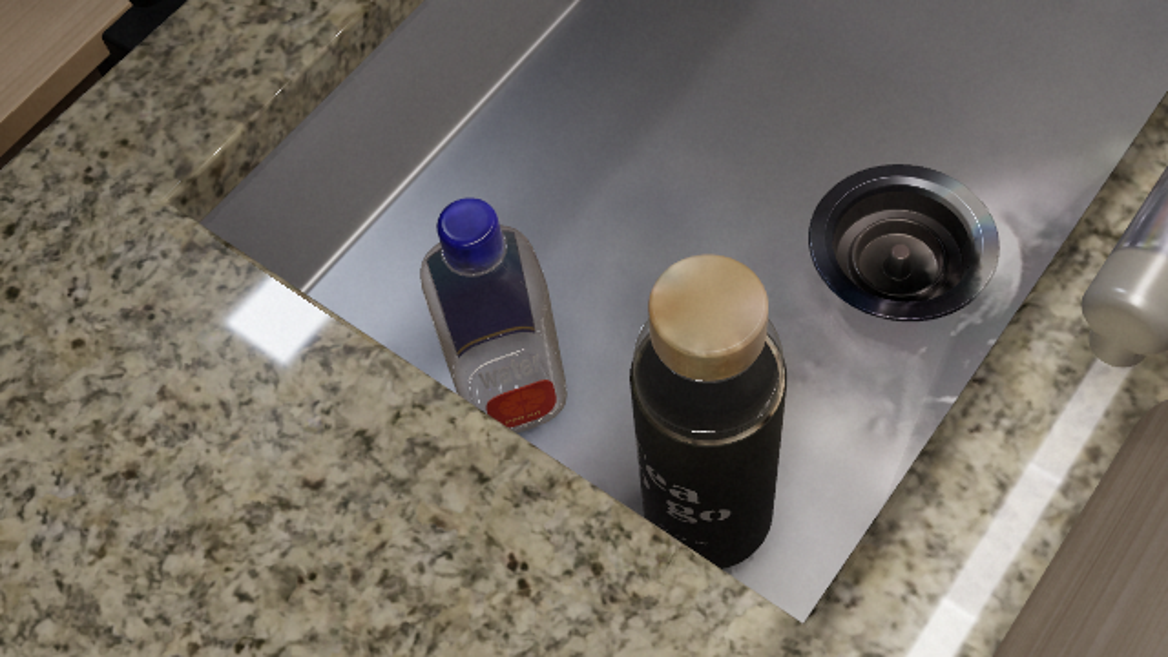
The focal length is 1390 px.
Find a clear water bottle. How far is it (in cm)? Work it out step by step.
Pixel: (517, 353)
Edges: (441, 350), (552, 313)
Apparent span = sqrt((552 - 441)^2 + (350 - 313)^2) = 117 px
True span: about 6.1 cm
Distance from the camera = focal length * true span / apparent span = 1390 * 6.1 / 117 = 72.5 cm
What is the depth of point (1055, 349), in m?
0.62
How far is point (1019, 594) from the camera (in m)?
0.57
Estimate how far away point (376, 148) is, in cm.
86.6
